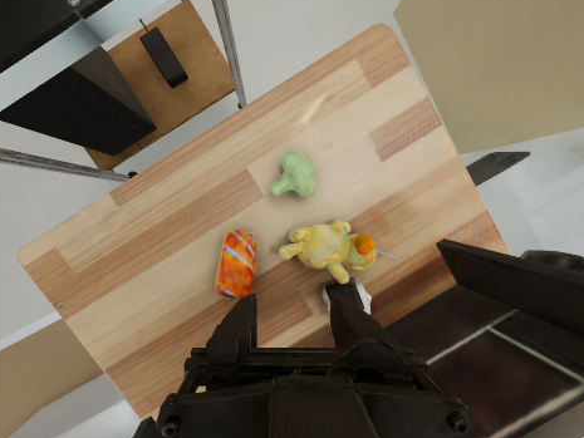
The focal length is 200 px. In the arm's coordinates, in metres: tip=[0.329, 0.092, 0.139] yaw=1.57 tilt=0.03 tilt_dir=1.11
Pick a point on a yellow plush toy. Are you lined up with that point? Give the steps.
Yellow plush toy: pixel (353, 252)
Spot straight below the gripper: (284, 277)
Offset right in the image ~ 0.053 m
Offset up in the image ~ 0.030 m
Image right, in the arm's axes = (cos(yaw), sin(yaw)) = (cos(1.57), sin(1.57)) = (0.001, 1.000)
Image up, in the arm's axes = (-sin(yaw), cos(yaw)) = (-1.000, 0.001)
Move = offset right * image right + offset up * image up = 0.053 * (0.001, 1.000) + 0.030 * (-1.000, 0.001) = (-0.030, 0.053) m
Goal = tip + move = (0.329, 0.092) + (-0.030, 0.053) = (0.299, 0.145) m
Distance to move = sqrt((-0.030)**2 + 0.053**2) = 0.061 m
Lined up (within 0.02 m)? 0.061 >= 0.02, so no
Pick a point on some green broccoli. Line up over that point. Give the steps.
Green broccoli: pixel (302, 170)
Spot straight below the gripper: (284, 277)
Offset right in the image ~ 0.010 m
Offset up in the image ~ 0.095 m
Image right, in the arm's axes = (cos(yaw), sin(yaw)) = (cos(1.57), sin(1.57)) = (0.001, 1.000)
Image up, in the arm's axes = (-sin(yaw), cos(yaw)) = (-1.000, 0.001)
Move = offset right * image right + offset up * image up = 0.010 * (0.001, 1.000) + 0.095 * (-1.000, 0.001) = (-0.095, 0.010) m
Goal = tip + move = (0.329, 0.092) + (-0.095, 0.010) = (0.234, 0.102) m
Distance to move = sqrt((-0.095)**2 + 0.010**2) = 0.096 m
Lined up before moving (within 0.02 m)? 0.096 >= 0.02, so no
